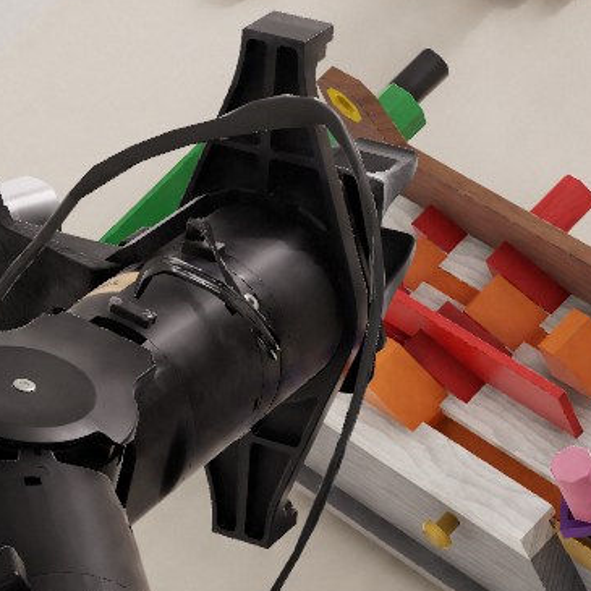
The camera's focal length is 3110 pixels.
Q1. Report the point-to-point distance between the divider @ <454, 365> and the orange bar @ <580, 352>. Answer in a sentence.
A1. I'd say 2.1 inches.

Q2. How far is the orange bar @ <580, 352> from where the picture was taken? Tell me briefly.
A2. About 44.6 inches.

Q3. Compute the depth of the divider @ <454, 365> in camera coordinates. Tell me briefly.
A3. About 45.7 inches from the camera.

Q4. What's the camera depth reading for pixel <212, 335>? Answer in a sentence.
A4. Pixel <212, 335> sits about 32.8 inches away.

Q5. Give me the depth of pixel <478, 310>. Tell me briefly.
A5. About 46.1 inches.

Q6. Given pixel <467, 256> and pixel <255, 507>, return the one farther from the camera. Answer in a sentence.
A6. The more distant is pixel <467, 256>.

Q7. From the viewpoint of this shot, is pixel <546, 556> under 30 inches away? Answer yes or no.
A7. No

